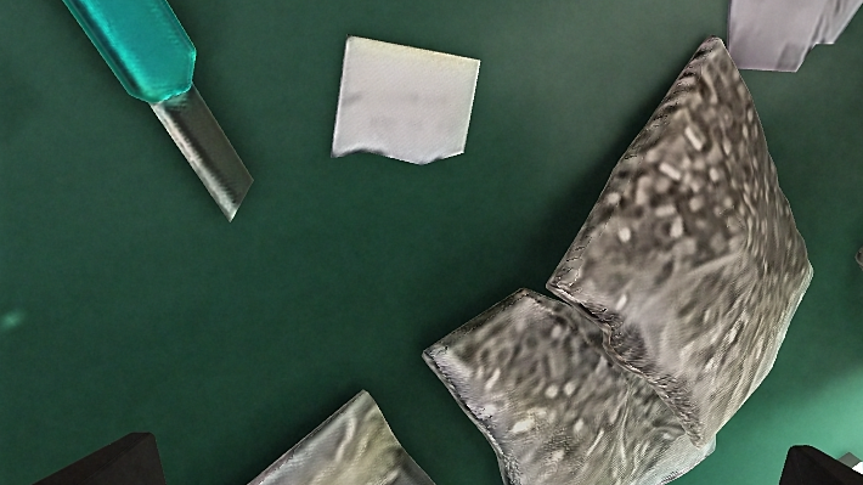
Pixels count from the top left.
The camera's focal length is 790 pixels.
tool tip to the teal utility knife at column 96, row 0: 0.200 metres
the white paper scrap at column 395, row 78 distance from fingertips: 0.227 metres
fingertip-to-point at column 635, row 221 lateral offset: Right 0.075 metres
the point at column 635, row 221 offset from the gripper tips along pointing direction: 0.251 metres
